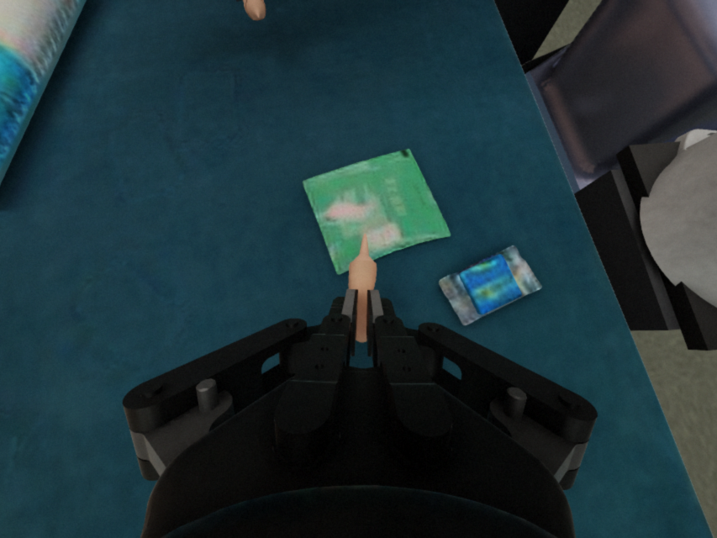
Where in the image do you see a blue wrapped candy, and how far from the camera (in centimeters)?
(482, 282), 19.4 centimeters

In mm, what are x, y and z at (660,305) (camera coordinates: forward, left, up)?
(201, -237, -28)

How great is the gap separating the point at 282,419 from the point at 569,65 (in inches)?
22.61

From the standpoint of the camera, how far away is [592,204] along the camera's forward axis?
0.25 metres

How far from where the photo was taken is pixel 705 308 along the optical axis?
188mm

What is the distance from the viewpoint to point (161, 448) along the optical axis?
0.07 m

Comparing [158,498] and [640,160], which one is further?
[640,160]

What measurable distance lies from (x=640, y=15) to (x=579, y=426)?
1.567ft

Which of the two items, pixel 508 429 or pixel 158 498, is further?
pixel 508 429

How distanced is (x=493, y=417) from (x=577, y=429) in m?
0.02

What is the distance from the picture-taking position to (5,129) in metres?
0.22

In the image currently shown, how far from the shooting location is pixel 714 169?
0.18 metres

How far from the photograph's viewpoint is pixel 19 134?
0.753 feet

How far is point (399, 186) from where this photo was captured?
0.722 feet

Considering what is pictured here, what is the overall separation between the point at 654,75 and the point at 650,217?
0.722 feet

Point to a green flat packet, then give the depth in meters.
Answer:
(349, 211), 0.214 meters

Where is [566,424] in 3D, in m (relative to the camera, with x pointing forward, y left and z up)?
(0.067, -0.054, -0.040)

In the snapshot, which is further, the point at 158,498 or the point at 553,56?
the point at 553,56

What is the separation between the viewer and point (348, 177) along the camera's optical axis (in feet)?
0.73
